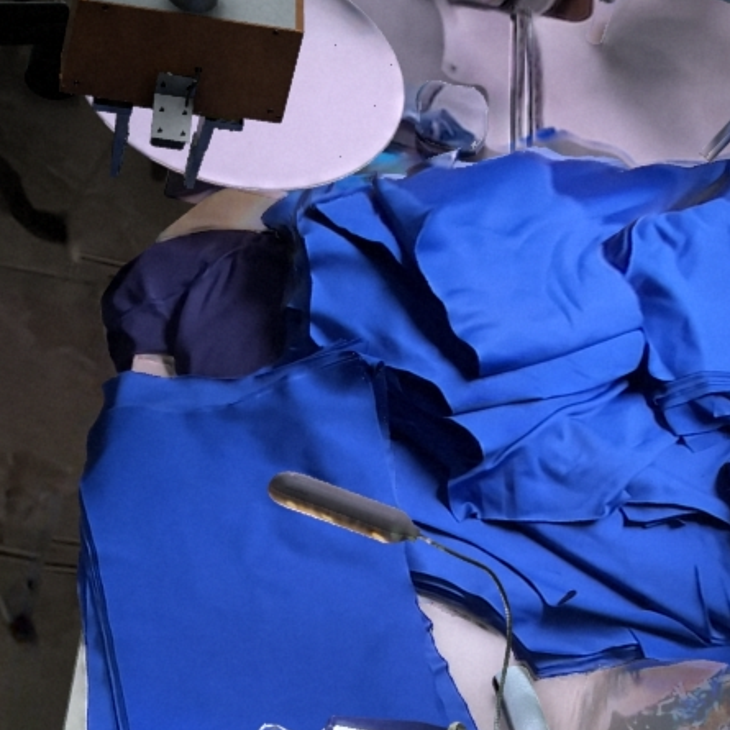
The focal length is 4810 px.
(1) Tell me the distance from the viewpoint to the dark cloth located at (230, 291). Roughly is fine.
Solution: approx. 12 feet
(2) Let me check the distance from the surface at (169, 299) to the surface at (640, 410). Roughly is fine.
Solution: approx. 1 foot
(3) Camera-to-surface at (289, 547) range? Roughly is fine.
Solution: approx. 11 feet
